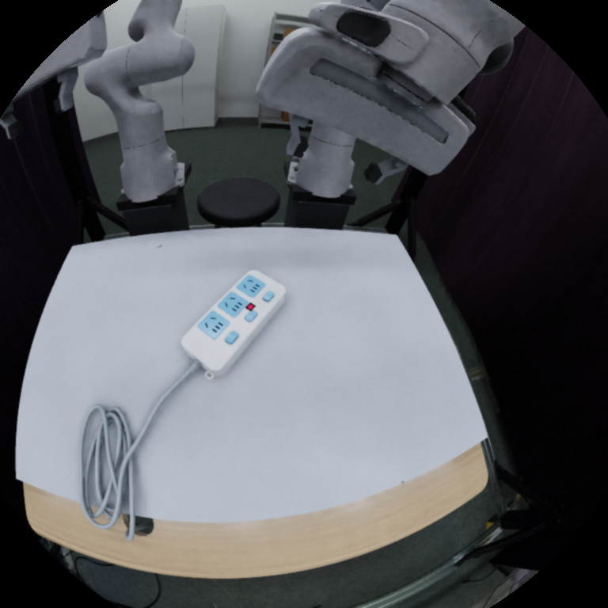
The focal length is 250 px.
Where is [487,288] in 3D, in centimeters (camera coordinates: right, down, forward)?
(101.9, -8.6, 109.9)

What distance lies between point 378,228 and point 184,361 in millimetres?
1663

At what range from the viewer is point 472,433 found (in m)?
0.302

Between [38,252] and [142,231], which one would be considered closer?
[142,231]

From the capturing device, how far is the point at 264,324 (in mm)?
355

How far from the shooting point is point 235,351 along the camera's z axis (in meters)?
0.302

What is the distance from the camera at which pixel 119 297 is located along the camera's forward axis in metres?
0.340

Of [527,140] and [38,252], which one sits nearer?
[527,140]

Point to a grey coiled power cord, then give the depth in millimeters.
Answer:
(101, 433), 209 millimeters

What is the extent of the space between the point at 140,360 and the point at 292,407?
226 millimetres

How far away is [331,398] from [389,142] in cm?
30.8

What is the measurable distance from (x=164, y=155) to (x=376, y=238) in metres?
0.544

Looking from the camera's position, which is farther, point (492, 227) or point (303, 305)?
point (492, 227)

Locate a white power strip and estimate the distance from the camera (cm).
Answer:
(235, 307), 33.8 cm

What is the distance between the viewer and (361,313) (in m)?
0.408

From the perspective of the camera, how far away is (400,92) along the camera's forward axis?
0.122m

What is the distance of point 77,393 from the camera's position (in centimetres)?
23.4

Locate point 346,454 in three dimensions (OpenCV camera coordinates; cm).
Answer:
(5.4, 19.4, 27.1)

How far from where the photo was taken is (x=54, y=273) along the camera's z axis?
2.948ft
